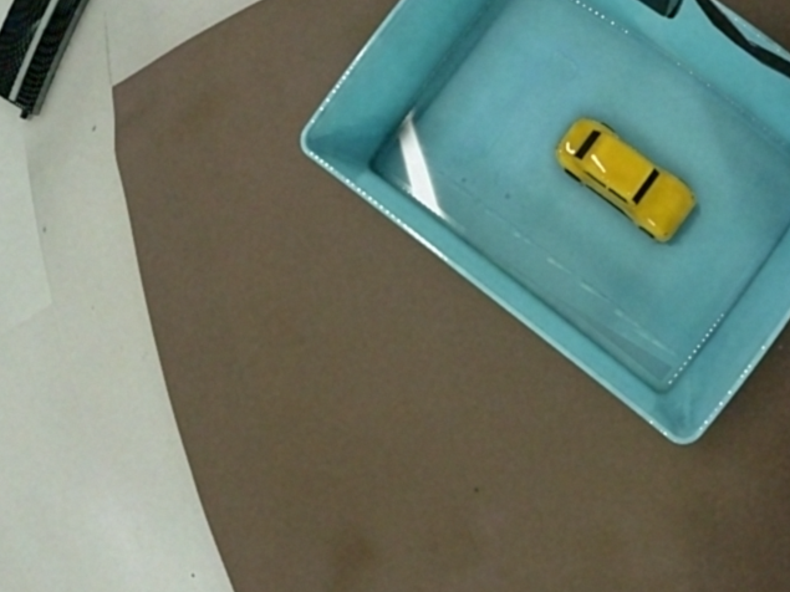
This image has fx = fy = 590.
<question>Find the distance between the yellow toy car and the camera.
[A] 1282 millimetres
[B] 2320 millimetres
[C] 708 millimetres
[D] 391 millimetres</question>
<answer>[D] 391 millimetres</answer>
<question>How long is the yellow toy car?
[A] 56 millimetres
[B] 30 millimetres
[C] 105 millimetres
[D] 16 millimetres</question>
<answer>[C] 105 millimetres</answer>
